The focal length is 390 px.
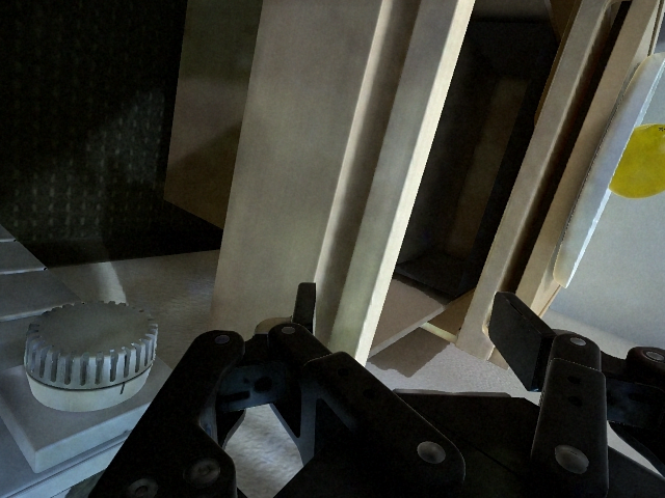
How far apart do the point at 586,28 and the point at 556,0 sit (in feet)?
0.417

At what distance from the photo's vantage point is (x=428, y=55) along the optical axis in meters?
0.197

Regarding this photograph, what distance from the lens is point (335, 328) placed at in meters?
0.246

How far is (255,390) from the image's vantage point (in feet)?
0.367

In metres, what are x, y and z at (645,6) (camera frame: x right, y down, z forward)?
(0.267, -0.207, 0.334)

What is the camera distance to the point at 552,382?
0.297 ft

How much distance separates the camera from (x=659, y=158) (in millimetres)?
351

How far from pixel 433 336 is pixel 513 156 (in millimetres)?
368

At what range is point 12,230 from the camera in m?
0.634

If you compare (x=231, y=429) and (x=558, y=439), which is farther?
(x=231, y=429)

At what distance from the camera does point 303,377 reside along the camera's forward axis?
3.78 inches

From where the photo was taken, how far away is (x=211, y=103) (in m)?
0.638

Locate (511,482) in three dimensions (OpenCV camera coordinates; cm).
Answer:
(3.3, 4.3, 7.1)

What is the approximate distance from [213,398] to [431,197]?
1.648ft

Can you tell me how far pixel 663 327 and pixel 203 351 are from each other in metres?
1.159

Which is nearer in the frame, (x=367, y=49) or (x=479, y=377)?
(x=367, y=49)

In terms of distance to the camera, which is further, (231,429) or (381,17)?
(381,17)
